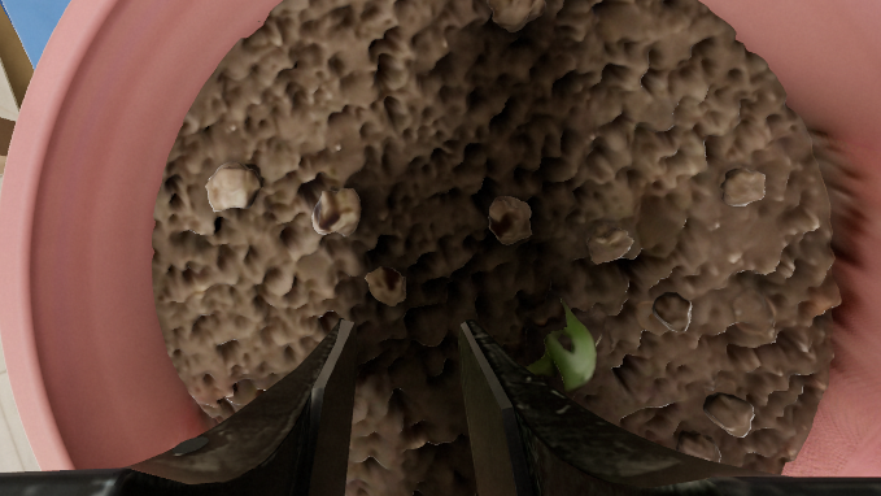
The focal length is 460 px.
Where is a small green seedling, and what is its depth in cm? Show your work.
Location: (585, 360)
Endpoints: (546, 335), (596, 362)
Apparent span = √((596 − 546)² + (362 − 335)²) = 57 px
Physical span ≈ 2.3 cm
Depth = focal length × physical span ÷ apparent span = 460 × 2.3 ÷ 57 = 18.6 cm
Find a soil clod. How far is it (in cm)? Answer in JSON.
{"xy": [345, 204], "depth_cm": 16.8}
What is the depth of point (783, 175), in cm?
17.7
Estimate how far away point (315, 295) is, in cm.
18.7
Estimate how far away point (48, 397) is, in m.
0.148
